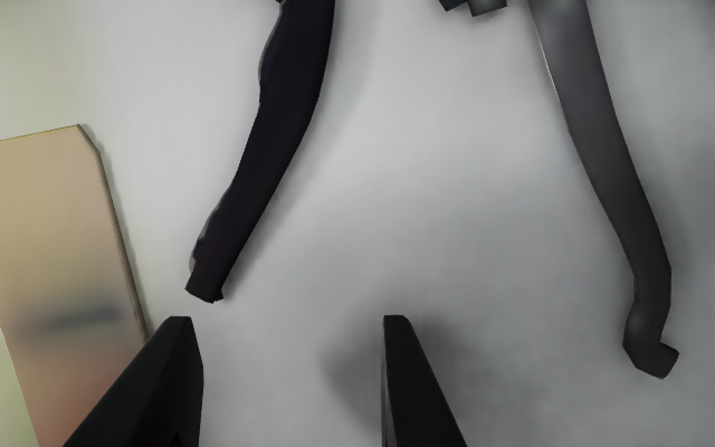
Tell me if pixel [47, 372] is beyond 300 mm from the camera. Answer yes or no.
no
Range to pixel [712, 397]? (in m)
0.118 m
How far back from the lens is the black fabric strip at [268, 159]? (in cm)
10.9 cm
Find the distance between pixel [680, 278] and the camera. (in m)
0.114 m
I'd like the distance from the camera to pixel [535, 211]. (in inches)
4.4 in
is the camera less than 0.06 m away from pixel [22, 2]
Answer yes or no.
no
